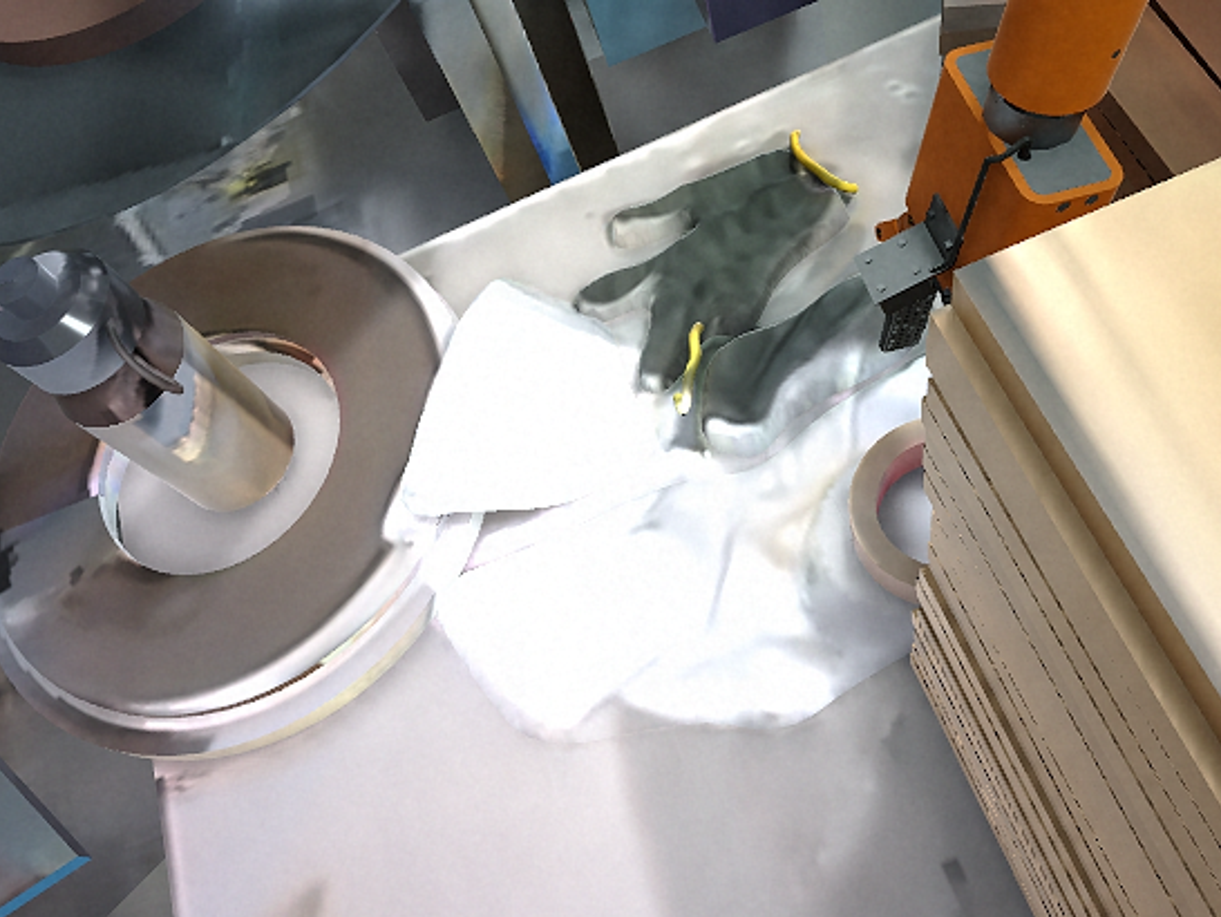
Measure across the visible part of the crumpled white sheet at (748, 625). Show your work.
Actual span ~ 17.0 cm
Opposite edges: (680, 483), (795, 722)
Span in pixels = sqrt((795 - 680)**2 + (722 - 483)**2) = 265 px
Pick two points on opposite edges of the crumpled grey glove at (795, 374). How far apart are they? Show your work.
Actual span ~ 6.4 cm
Opposite edges: (764, 327), (816, 404)
Span in pixels = sqrt((816 - 764)**2 + (404 - 327)**2) = 93 px
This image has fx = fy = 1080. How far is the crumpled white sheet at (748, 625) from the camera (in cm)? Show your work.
Distance = focal length * actual span / span in pixels = 1080 * 17.0 / 265 = 69.3 cm
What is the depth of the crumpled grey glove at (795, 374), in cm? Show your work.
Distance = focal length * actual span / span in pixels = 1080 * 6.4 / 93 = 74.3 cm
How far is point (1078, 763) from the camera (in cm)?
35.8
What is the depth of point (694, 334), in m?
0.714
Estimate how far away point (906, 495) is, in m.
0.665
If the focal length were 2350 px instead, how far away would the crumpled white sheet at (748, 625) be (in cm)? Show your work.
Distance = focal length * actual span / span in pixels = 2350 * 17.0 / 265 = 150.8 cm
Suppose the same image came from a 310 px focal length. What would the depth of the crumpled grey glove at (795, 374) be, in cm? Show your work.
Distance = focal length * actual span / span in pixels = 310 * 6.4 / 93 = 21.3 cm
